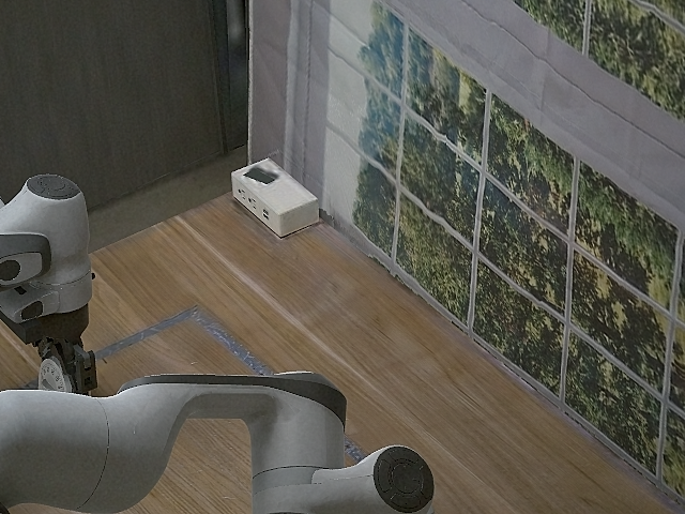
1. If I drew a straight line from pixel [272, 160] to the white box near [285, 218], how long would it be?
0.21 m
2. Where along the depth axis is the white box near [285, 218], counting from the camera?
3.72 m
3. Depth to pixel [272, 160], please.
3.90 m
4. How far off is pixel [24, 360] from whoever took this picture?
3.54 m
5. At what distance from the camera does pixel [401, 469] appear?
2.48 m
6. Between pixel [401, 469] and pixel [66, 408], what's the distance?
0.36 m
